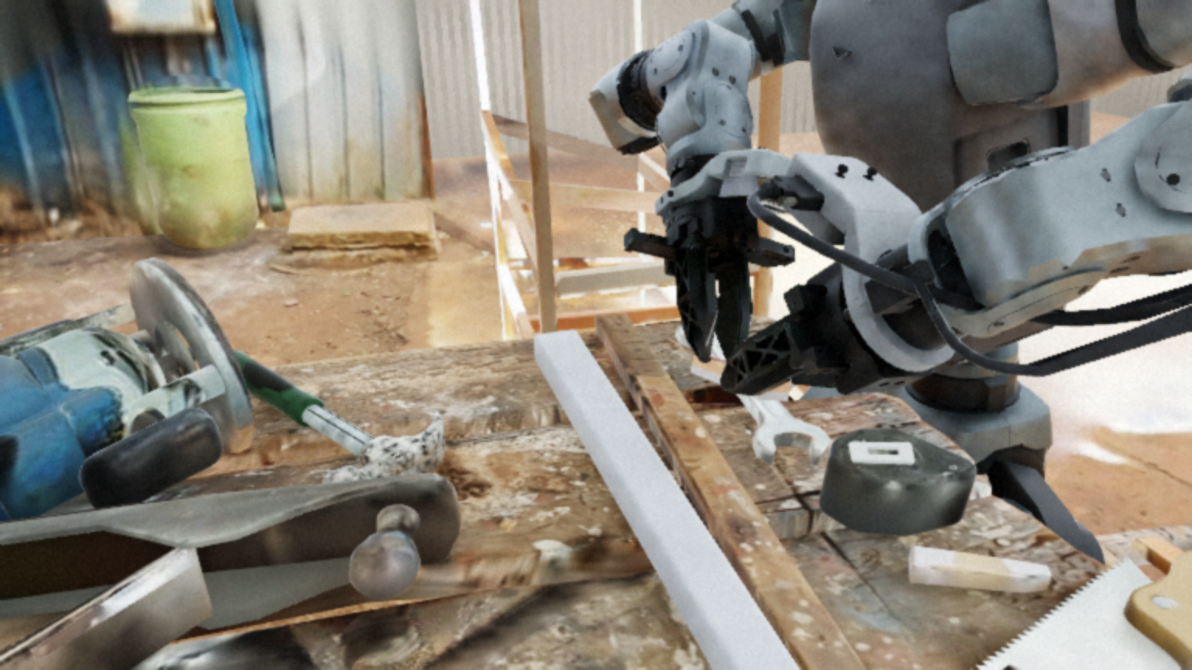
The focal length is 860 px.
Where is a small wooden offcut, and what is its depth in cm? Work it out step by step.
Location: (953, 566)
Opposite edges: (908, 563), (1050, 579)
Size in pixels = √((1050 - 908)² + (579 - 563)²) = 143 px
Actual size ≈ 7.4 cm
Distance from the camera = focal length × actual size / size in pixels = 860 × 7.4 / 143 = 44.5 cm
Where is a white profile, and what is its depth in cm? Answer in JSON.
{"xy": [689, 551], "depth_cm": 47.3}
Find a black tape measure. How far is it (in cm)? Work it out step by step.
Location: (863, 466)
Opposite edges: (825, 469), (968, 500)
Size in pixels = √((968 - 825)² + (500 - 469)²) = 146 px
Actual size ≈ 8.5 cm
Distance from the camera = focal length × actual size / size in pixels = 860 × 8.5 / 146 = 50.1 cm
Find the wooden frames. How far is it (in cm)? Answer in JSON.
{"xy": [644, 272], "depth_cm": 157.8}
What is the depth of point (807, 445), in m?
0.613
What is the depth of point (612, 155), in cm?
236.5
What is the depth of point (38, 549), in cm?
47.4
